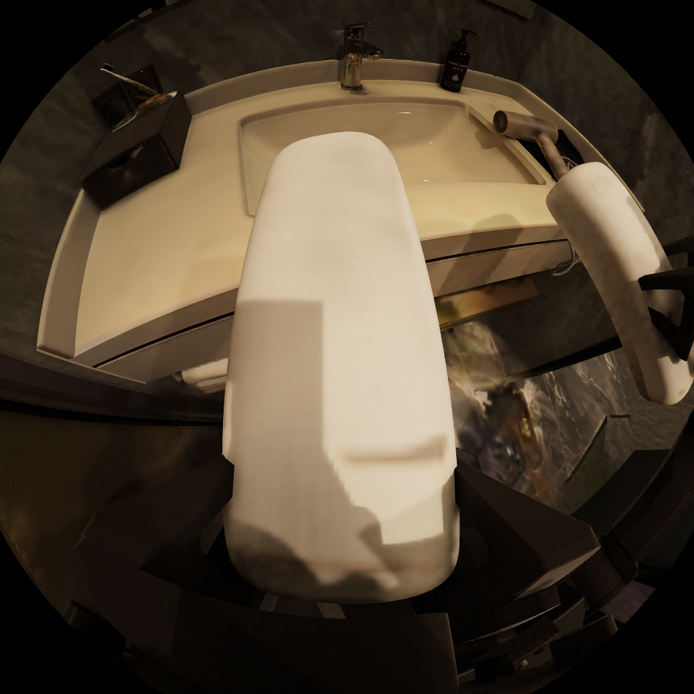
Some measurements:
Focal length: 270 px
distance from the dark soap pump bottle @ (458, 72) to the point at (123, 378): 0.996 m
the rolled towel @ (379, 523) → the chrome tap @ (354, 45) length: 0.655 m
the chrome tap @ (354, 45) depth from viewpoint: 0.279 m
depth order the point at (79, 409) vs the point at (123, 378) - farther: the point at (123, 378)
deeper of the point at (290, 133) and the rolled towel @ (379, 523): the point at (290, 133)
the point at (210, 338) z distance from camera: 0.362 m
